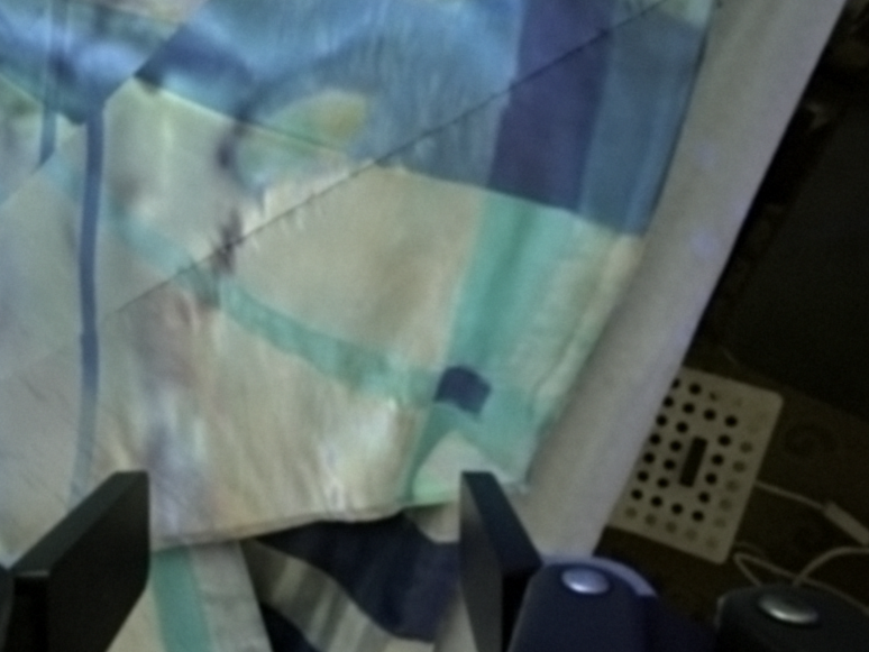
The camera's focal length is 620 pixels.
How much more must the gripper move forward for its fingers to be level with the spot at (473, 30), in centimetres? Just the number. 7.1
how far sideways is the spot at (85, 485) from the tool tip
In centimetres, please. left by 9.8
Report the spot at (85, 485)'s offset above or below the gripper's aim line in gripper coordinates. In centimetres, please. down by 4.1
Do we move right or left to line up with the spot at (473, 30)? right
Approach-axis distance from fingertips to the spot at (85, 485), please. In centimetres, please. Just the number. 12.6
